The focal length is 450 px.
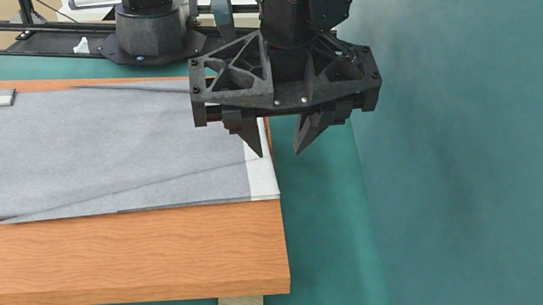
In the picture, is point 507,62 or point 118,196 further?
point 118,196

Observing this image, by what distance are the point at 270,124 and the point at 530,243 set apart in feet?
1.633

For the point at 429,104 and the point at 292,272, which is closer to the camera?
the point at 429,104

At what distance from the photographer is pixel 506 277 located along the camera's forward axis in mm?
271

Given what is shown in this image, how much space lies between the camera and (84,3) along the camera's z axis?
120.4 cm

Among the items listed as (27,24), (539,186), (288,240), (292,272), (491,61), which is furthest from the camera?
(27,24)

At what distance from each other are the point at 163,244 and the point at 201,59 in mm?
160

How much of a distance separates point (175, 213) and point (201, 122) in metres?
0.105

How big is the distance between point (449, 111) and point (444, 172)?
52 millimetres

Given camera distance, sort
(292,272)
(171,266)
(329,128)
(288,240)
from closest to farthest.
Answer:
1. (171,266)
2. (292,272)
3. (288,240)
4. (329,128)

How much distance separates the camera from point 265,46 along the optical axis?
0.325m

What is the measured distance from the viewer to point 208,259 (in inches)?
14.63

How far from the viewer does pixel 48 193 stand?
430mm

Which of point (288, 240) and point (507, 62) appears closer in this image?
point (507, 62)

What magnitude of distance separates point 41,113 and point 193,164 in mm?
225

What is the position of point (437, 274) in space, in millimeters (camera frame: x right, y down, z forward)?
(138, 101, 372)

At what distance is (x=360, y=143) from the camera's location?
25.25 inches

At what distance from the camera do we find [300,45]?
30.8cm

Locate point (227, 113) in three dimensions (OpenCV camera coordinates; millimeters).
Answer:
(-34, -30, 347)

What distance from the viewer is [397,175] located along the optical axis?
19.58 inches

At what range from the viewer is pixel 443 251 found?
368 millimetres

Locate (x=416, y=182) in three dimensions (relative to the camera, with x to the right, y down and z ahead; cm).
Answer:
(14.4, 3.0, 44.5)

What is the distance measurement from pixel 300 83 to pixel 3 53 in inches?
30.48
